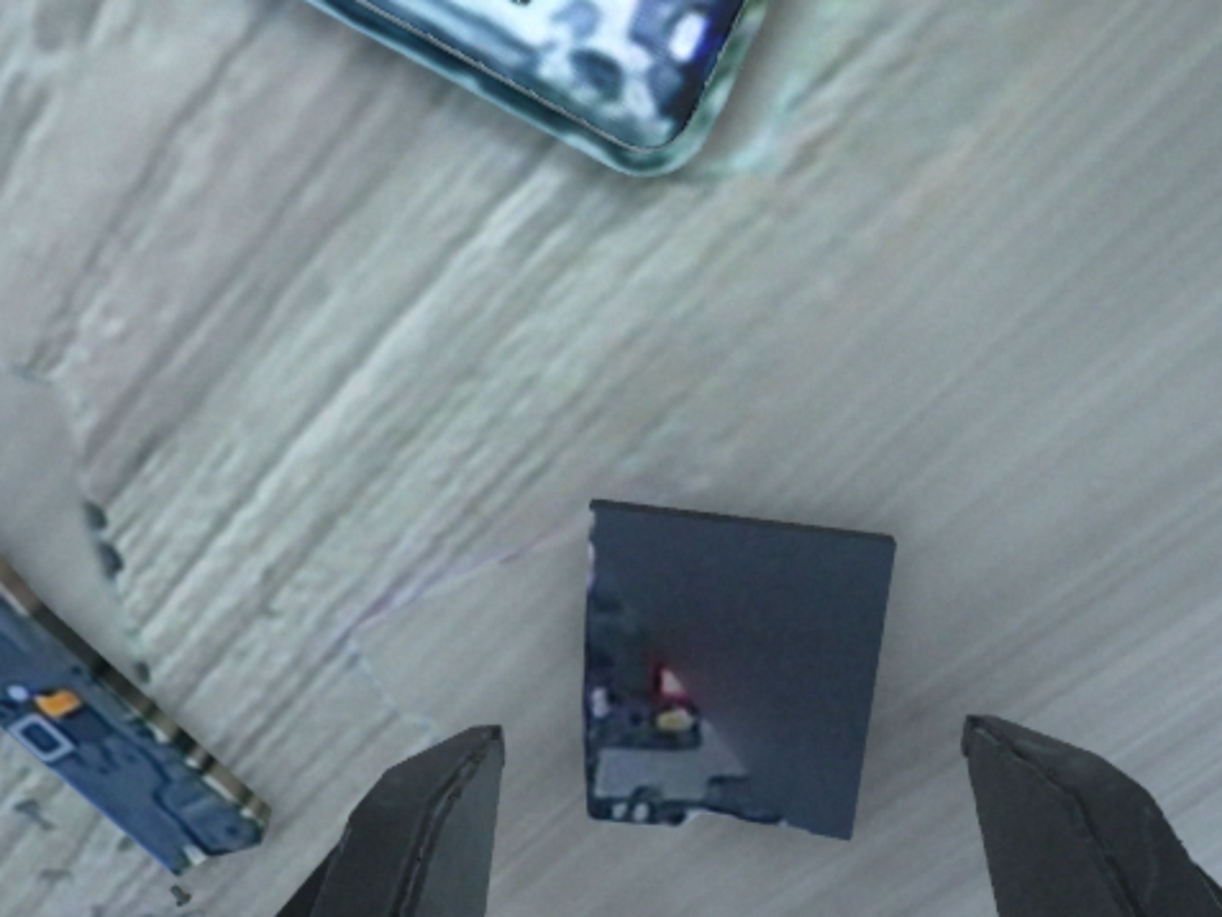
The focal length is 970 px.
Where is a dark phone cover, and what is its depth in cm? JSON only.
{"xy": [774, 697], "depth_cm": 14.7}
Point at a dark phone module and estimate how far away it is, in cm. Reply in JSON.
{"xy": [185, 815], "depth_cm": 15.6}
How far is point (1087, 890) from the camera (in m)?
0.085
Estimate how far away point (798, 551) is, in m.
0.135
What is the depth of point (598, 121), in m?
0.106
